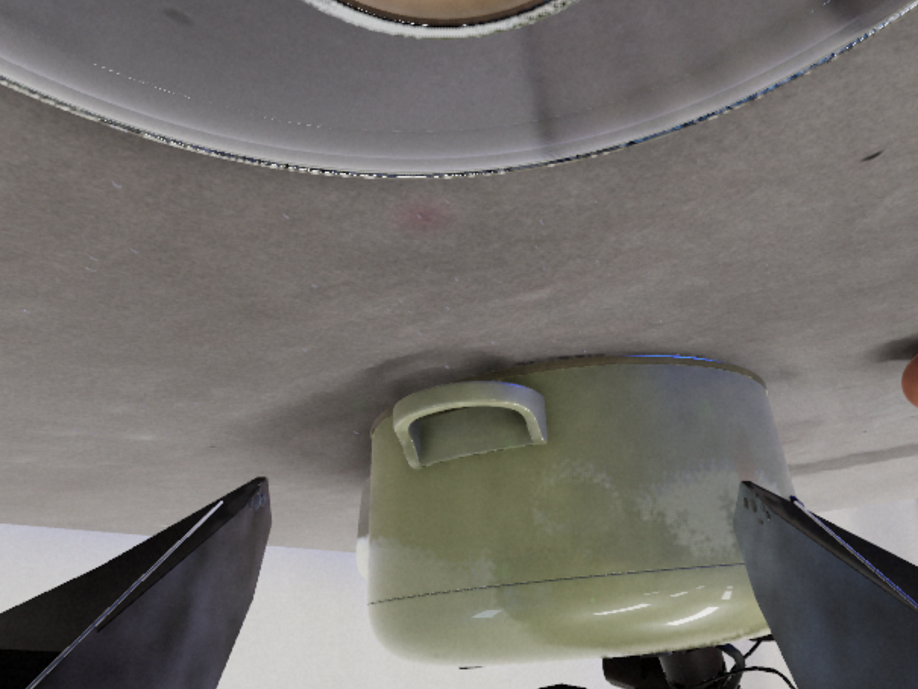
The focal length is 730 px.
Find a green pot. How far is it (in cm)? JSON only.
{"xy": [610, 466], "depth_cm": 32.8}
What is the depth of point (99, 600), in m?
0.091
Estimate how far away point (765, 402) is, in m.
0.397
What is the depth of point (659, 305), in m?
0.304
